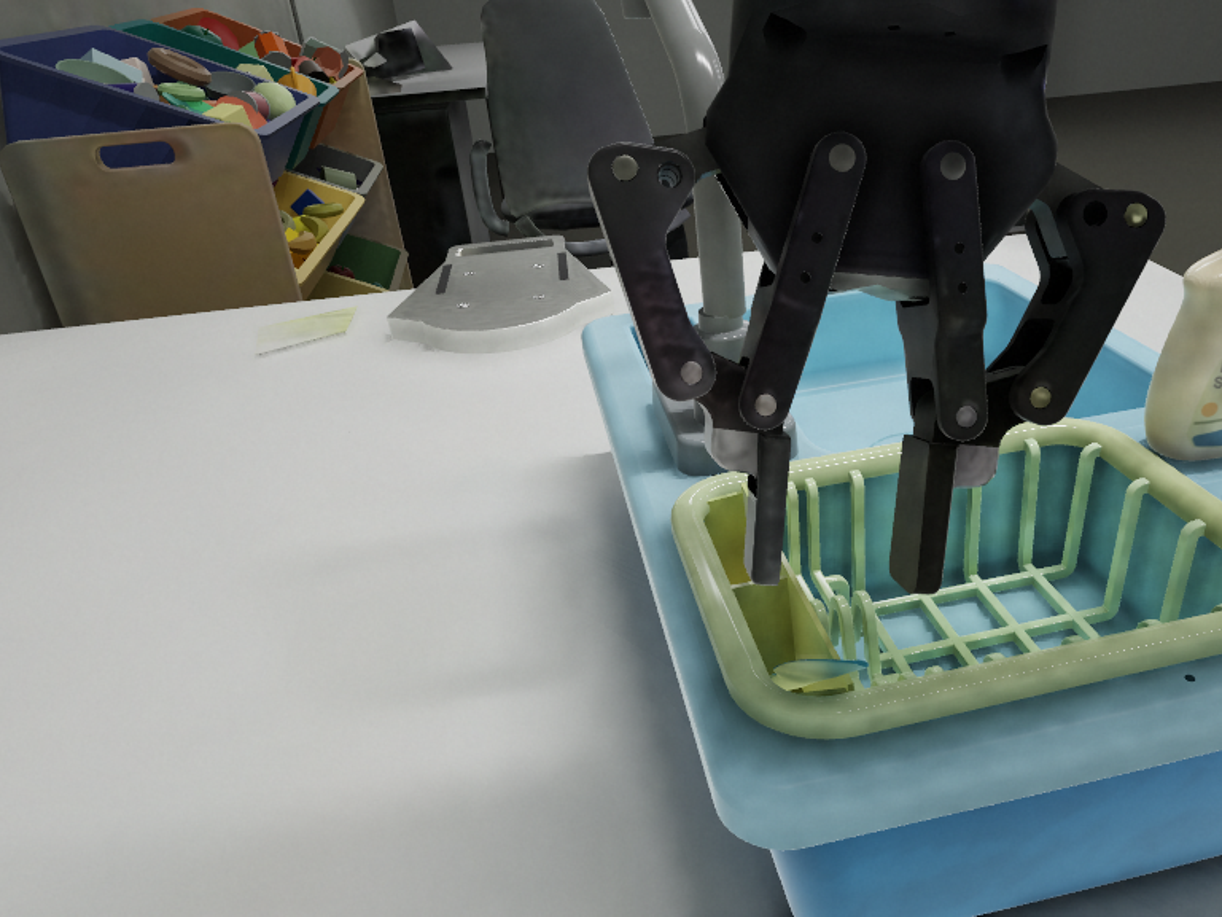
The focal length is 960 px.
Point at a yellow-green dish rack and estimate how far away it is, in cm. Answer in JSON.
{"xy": [735, 613], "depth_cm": 29.7}
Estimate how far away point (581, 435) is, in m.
0.65
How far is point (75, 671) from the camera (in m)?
0.47
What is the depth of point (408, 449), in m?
0.65
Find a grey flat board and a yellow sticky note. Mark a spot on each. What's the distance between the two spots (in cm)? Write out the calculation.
Grey flat board: at (511, 304), depth ≈ 84.4 cm
Yellow sticky note: at (320, 328), depth ≈ 87.6 cm
Gap in the image plane ≈ 18.1 cm
Depth gap = 87.6 - 84.4 = 3.2 cm
Total distance = √(gap in the image plane² + depth gap²) = √(18.1² + 3.2²) = 18.4 cm
